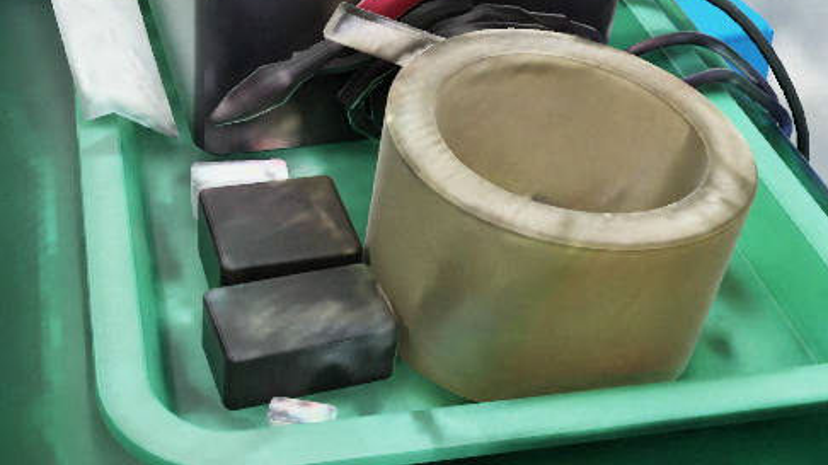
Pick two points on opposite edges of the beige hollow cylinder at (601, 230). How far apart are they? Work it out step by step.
Physical span: about 9.2 cm
Endpoints: (371, 194), (733, 252)
Apparent span = sqrt((733 - 371)^2 + (252 - 194)^2) = 367 px
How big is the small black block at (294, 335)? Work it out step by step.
Physical span: about 5.1 cm
Endpoints: (204, 353), (396, 315)
Apparent span = sqrt((396 - 204)^2 + (353 - 315)^2) = 196 px
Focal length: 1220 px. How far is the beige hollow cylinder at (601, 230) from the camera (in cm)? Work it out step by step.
Distance from the camera = focal length * physical span / apparent span = 1220 * 9.2 / 367 = 30.6 cm
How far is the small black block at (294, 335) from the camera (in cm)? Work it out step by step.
Distance from the camera = focal length * physical span / apparent span = 1220 * 5.1 / 196 = 31.7 cm
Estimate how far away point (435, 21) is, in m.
0.37
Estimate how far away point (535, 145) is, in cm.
36.8
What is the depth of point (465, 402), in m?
0.32
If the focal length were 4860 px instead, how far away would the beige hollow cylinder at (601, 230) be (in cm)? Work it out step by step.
Distance from the camera = focal length * physical span / apparent span = 4860 * 9.2 / 367 = 121.8 cm
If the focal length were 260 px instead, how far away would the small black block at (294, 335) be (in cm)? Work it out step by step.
Distance from the camera = focal length * physical span / apparent span = 260 * 5.1 / 196 = 6.8 cm
